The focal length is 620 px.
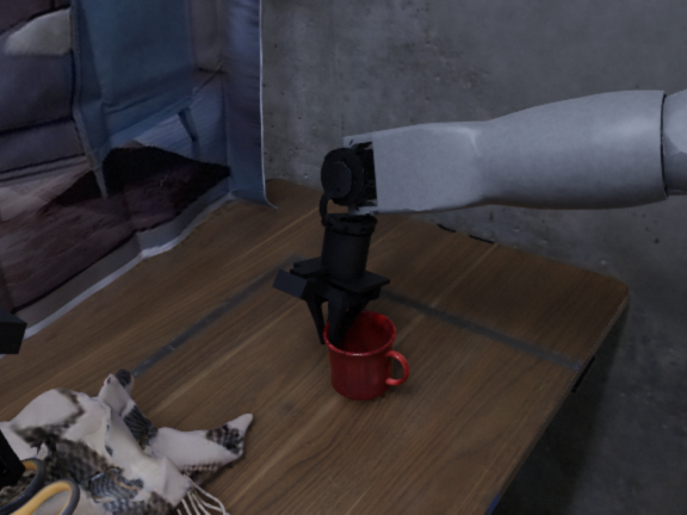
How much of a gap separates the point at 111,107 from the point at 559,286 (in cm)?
74.5

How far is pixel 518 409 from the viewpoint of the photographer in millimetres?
756

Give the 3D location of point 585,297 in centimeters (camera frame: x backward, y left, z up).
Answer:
(-93.3, -35.5, -5.9)

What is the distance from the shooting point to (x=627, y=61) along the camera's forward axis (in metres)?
0.831

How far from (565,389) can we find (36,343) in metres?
0.745

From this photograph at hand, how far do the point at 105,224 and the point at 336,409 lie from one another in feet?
1.619

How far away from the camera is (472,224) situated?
1.093 m

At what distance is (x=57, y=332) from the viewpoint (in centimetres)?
92.4

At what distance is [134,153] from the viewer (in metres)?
1.003

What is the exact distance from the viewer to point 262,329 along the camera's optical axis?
90.6 centimetres

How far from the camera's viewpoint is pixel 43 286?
901 mm

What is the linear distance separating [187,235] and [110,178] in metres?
0.216

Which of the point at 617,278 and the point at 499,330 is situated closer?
the point at 499,330

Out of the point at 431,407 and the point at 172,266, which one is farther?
the point at 172,266

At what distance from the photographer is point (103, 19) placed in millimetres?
884

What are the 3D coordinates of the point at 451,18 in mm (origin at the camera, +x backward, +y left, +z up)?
(-950, -163, 363)

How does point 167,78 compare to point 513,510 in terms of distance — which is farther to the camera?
point 513,510
